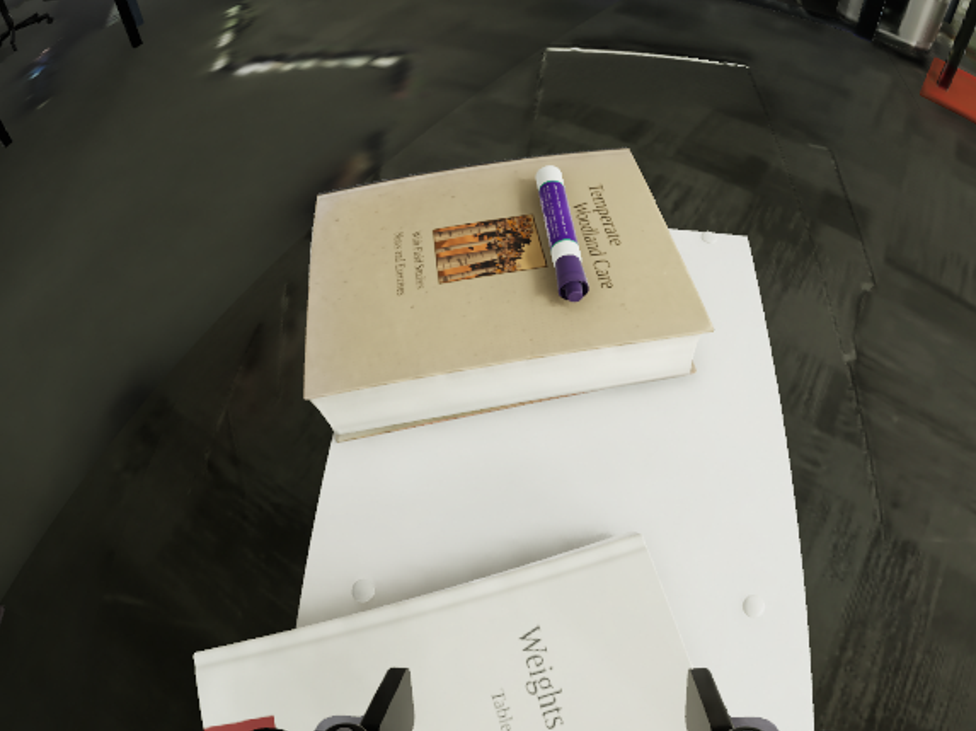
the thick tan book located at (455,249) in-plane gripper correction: 2.6 in to the left / 7.1 in up.
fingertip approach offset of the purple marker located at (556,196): 8.6 in.
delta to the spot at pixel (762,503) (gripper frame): 5.0 in to the right / 0.8 in up / 6.9 in forward.
